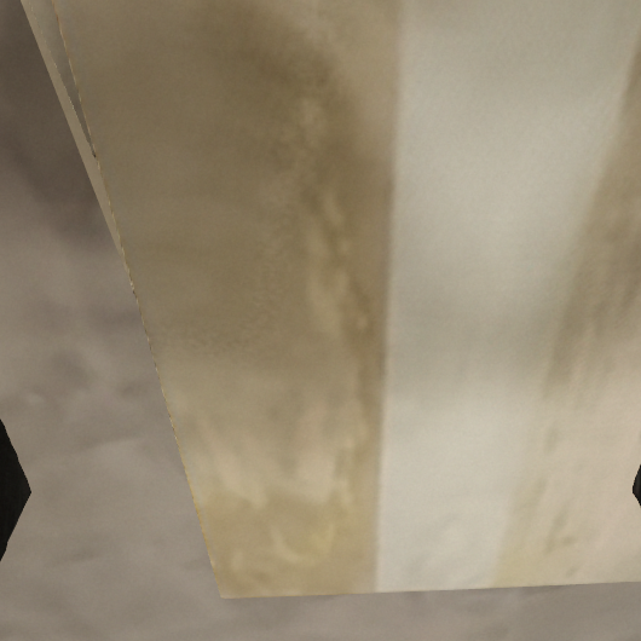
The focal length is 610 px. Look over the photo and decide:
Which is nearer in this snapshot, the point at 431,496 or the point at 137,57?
the point at 137,57

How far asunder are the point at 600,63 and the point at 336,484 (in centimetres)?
20.2

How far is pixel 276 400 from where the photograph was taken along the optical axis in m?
0.25

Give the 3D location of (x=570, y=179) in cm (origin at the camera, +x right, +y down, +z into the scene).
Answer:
(7.8, -4.4, 18.7)

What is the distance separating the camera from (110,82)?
0.17 meters

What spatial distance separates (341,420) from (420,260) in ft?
0.28

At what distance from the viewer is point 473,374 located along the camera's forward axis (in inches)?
9.45

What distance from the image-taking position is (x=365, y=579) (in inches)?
13.35

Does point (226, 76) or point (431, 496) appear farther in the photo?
point (431, 496)

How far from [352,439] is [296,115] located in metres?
0.14

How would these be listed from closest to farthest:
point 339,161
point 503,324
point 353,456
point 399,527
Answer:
1. point 339,161
2. point 503,324
3. point 353,456
4. point 399,527

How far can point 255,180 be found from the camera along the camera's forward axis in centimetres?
18.6

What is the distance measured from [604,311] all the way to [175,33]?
17.0cm

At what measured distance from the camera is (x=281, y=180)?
186 mm

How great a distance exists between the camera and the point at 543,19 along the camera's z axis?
0.16 metres

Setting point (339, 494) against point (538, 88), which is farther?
point (339, 494)

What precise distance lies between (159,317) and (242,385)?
0.145 ft

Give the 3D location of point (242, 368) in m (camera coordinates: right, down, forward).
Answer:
(-0.030, 0.018, 0.236)

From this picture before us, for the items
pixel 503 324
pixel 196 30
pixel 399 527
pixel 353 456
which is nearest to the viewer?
pixel 196 30

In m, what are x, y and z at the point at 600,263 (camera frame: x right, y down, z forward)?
(0.096, -0.020, 0.207)

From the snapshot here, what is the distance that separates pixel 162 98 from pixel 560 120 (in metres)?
0.11

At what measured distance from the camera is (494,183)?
187 millimetres

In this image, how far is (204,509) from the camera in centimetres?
29.5
